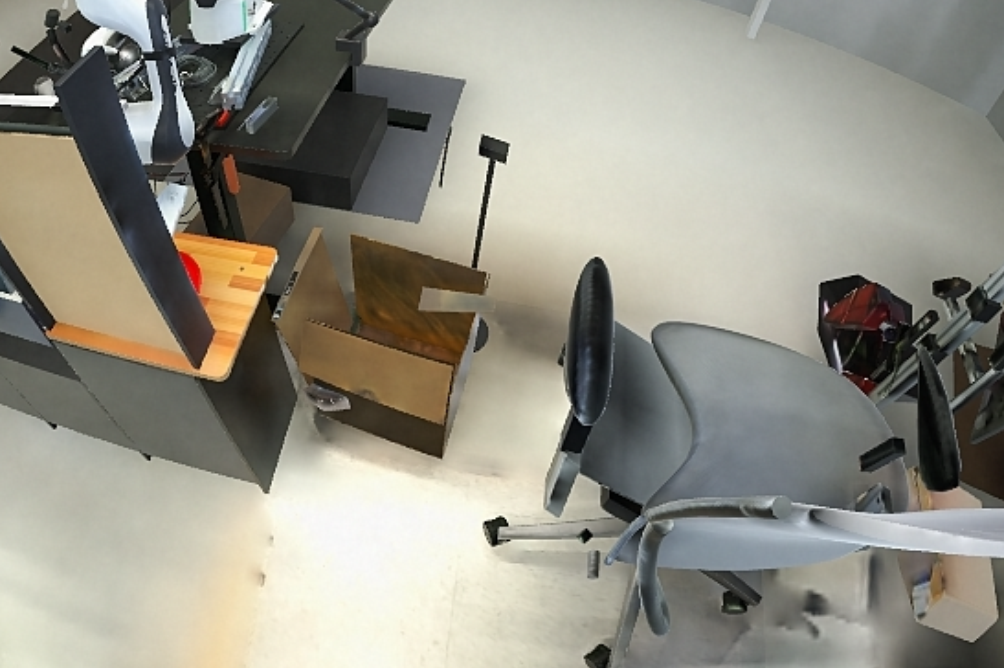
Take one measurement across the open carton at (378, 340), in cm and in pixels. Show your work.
Physical span ≈ 44.1 cm
Edges: (275, 310), (469, 367)
Apparent span = sqrt((469 - 275)^2 + (367 - 310)^2) = 202 px
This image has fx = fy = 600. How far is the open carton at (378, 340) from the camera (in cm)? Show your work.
Depth = focal length * physical span / apparent span = 600 * 44.1 / 202 = 131.0 cm
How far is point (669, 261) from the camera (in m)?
2.034
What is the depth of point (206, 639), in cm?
105.9
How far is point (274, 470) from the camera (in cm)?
132.9
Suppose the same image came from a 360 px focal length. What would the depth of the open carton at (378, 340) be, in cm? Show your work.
Depth = focal length * physical span / apparent span = 360 * 44.1 / 202 = 78.6 cm
